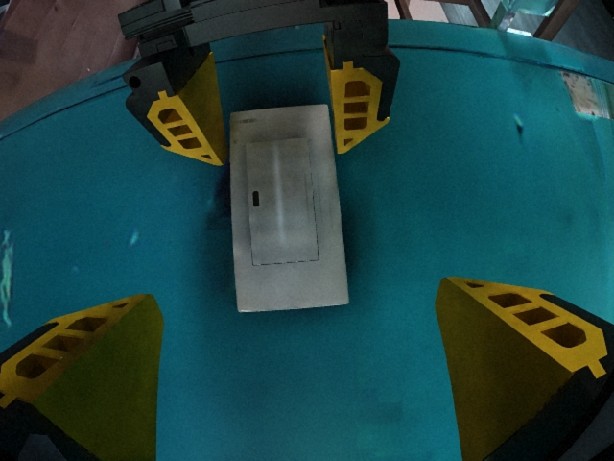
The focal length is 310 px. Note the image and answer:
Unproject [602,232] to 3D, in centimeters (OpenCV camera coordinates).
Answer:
(23.4, 0.2, 16.2)

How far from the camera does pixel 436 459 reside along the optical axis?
155 mm

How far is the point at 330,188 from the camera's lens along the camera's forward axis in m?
0.17

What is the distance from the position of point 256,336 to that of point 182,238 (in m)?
0.08

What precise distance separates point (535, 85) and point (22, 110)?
55.4 centimetres

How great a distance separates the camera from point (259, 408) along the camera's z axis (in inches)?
6.82

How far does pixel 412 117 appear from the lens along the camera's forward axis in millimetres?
191

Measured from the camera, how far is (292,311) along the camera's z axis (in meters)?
0.18

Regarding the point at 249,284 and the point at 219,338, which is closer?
the point at 249,284

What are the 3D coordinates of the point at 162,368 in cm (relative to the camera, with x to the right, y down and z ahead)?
(-10.1, 9.6, 18.3)

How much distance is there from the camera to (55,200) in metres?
0.22

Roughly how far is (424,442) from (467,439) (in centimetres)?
12.3

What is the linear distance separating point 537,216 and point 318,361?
0.18m

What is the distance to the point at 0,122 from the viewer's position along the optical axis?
255 millimetres

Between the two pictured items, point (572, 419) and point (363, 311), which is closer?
point (572, 419)

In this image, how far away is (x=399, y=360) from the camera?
169 mm
